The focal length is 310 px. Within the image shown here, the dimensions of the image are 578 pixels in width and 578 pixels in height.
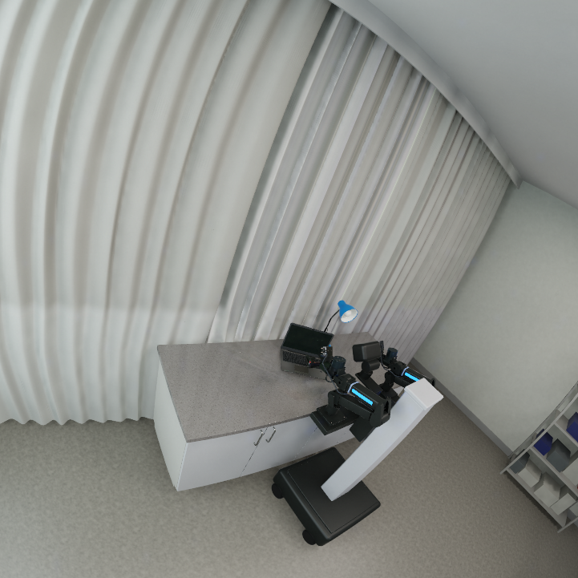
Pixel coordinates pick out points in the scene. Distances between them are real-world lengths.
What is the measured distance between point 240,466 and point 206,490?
0.330 metres

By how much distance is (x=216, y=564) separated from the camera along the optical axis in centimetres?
123.6

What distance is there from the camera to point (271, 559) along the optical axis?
4.491 ft

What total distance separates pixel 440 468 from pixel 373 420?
206.0 cm

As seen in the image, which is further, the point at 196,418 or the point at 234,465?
the point at 234,465

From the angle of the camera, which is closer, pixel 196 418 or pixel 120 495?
pixel 196 418

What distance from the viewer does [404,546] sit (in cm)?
161.7

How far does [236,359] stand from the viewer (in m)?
1.771

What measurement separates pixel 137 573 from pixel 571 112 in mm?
3375

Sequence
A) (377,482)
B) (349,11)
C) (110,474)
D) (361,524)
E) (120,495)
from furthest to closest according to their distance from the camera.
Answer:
(377,482) → (361,524) → (110,474) → (120,495) → (349,11)

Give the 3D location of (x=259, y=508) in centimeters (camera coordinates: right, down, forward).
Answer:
(-20.0, 146.3, 168.0)

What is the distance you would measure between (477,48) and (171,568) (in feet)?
10.371

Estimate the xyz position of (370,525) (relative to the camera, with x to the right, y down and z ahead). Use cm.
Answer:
(60.0, 175.7, 175.3)

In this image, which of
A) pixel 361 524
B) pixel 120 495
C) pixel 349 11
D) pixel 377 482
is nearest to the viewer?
pixel 349 11

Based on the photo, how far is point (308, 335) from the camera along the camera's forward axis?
1978mm

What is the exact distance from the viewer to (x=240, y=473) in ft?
5.693

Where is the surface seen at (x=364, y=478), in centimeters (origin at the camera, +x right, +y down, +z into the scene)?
(61.6, 156.6, 214.7)

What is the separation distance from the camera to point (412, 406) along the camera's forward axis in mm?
1275

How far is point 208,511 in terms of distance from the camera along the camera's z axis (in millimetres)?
1545

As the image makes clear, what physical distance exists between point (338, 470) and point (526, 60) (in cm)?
239.8

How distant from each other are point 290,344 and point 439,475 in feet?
6.800

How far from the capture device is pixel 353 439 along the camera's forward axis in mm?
2517
